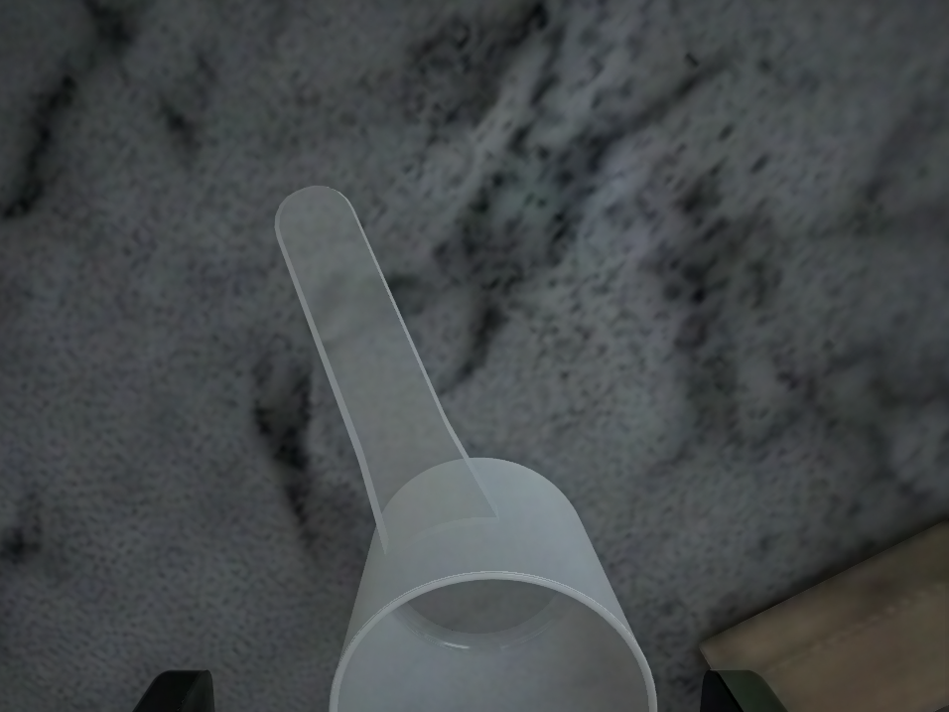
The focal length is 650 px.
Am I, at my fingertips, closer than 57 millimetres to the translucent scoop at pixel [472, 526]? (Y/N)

Y.

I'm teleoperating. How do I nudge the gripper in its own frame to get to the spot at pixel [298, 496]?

Left 32 millimetres, up 15 millimetres, forward 41 millimetres.

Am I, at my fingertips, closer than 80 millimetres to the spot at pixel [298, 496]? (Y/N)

Y.

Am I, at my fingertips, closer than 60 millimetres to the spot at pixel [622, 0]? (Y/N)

N.

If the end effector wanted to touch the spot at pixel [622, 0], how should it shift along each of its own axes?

Right 29 millimetres, up 107 millimetres, forward 39 millimetres.

